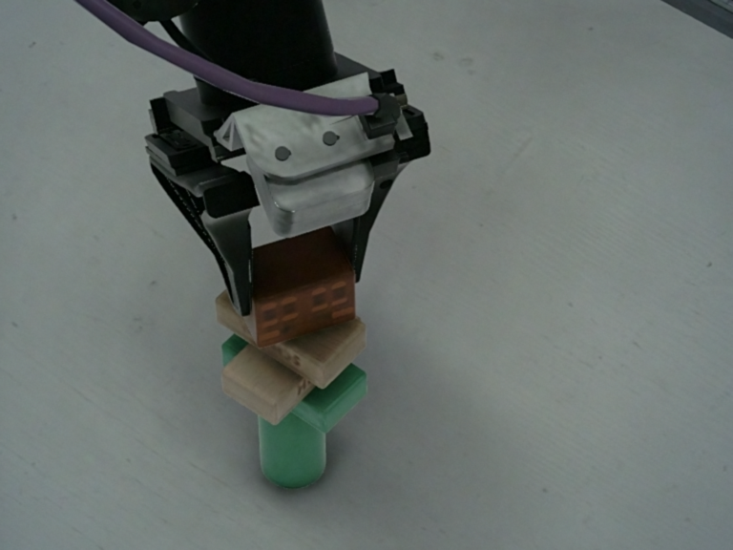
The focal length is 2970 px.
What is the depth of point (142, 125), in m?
1.51
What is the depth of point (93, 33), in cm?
155.8
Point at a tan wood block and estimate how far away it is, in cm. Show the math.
Position in the image: (265, 398)
Edge pixels: (229, 362), (295, 405)
Apparent size = sqrt((295 - 229)^2 + (405 - 362)^2) = 79 px
True size ≈ 3.4 cm
Depth = focal length * true size / apparent size = 2970 * 3.4 / 79 = 127.8 cm
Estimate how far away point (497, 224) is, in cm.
147.0
